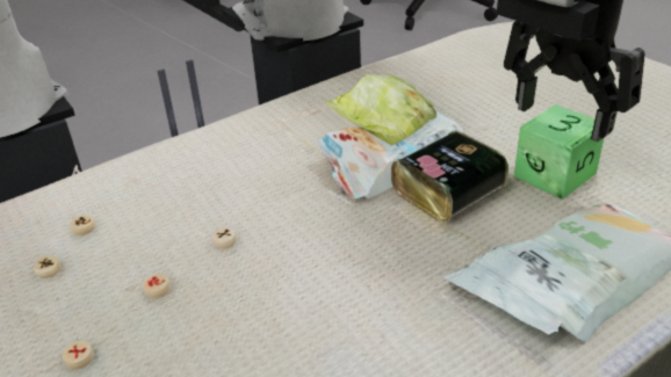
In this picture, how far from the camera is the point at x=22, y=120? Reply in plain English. Maybe 92.7 cm.
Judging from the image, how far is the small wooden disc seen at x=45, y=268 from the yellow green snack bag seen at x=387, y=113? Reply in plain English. About 40.4 cm apart.
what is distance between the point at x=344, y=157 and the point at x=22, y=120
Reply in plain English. roughly 45.5 cm
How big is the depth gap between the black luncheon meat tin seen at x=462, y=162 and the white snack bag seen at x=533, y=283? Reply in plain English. I'd say 12.4 cm.
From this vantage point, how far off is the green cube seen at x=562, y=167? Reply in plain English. That's 73.9 cm.
